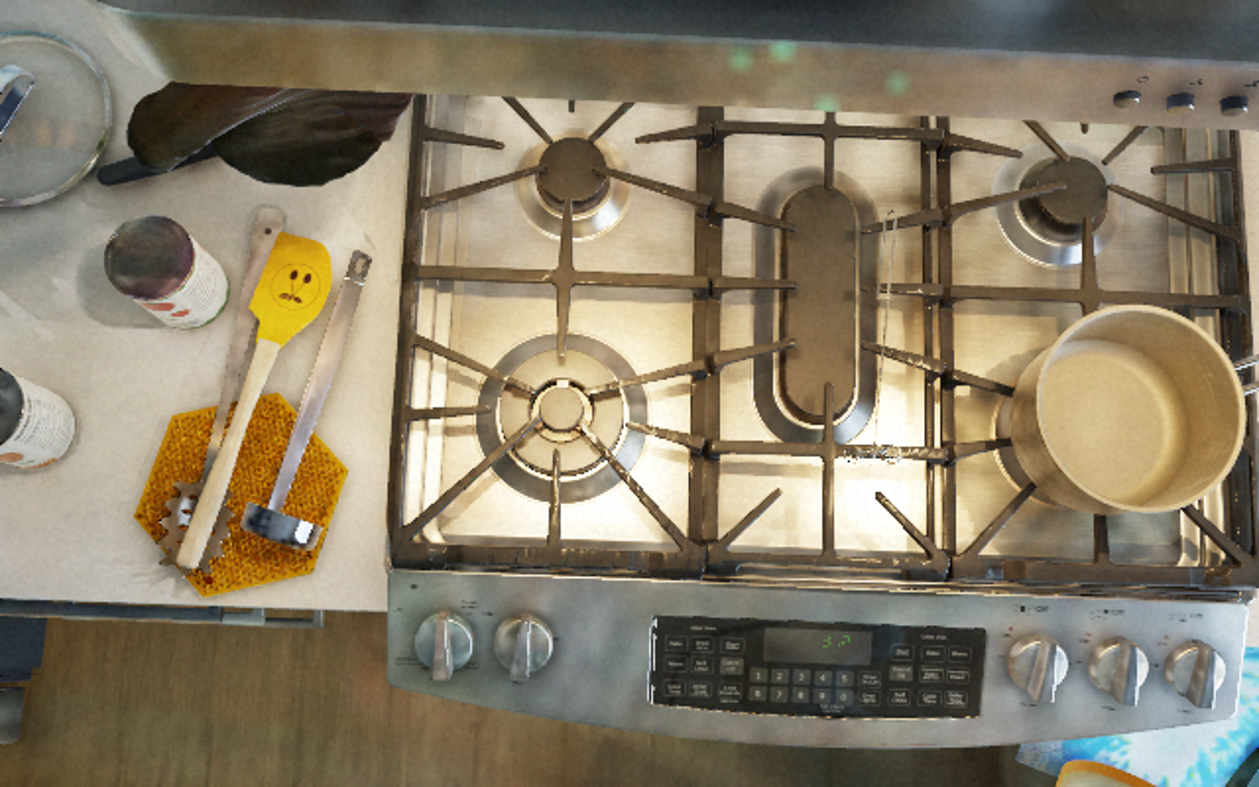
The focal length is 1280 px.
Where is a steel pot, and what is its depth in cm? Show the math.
Position in the image: (1098, 435)
Opposite edges: (1096, 513), (1164, 309)
Apparent size = sqrt((1164 - 1096)^2 + (513 - 309)^2) = 215 px
Actual size ≈ 17.8 cm
Distance from the camera = focal length * actual size / apparent size = 1280 * 17.8 / 215 = 106.0 cm
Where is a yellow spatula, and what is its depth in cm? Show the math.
Position in the image: (303, 262)
Opposite edges: (182, 566), (312, 240)
Apparent size = sqrt((312 - 182)^2 + (566 - 240)^2) = 351 px
Actual size ≈ 32.1 cm
Distance from the camera = focal length * actual size / apparent size = 1280 * 32.1 / 351 = 117.1 cm
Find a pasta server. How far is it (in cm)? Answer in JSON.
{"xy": [174, 532], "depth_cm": 113.4}
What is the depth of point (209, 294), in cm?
114.8
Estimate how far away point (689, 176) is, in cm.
126.4
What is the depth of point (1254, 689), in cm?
173.9
